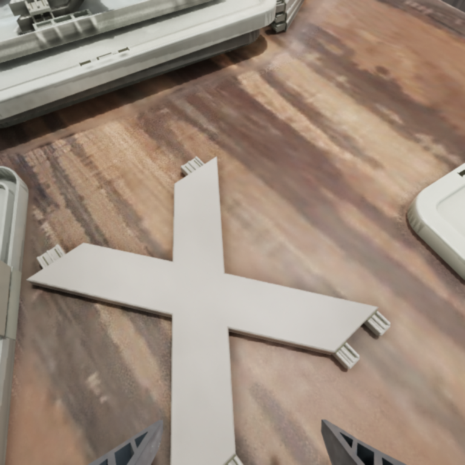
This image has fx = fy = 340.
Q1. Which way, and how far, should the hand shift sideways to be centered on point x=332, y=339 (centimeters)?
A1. 5.2 cm right

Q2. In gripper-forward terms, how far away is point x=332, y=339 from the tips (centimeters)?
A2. 6.9 cm

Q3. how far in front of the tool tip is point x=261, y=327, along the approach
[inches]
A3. 2.9 in

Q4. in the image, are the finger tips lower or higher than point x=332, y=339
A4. Lower

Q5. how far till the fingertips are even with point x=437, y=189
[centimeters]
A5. 12.0 cm

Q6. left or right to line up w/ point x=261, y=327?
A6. Right

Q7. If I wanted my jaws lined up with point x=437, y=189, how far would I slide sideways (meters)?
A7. 0.136 m right

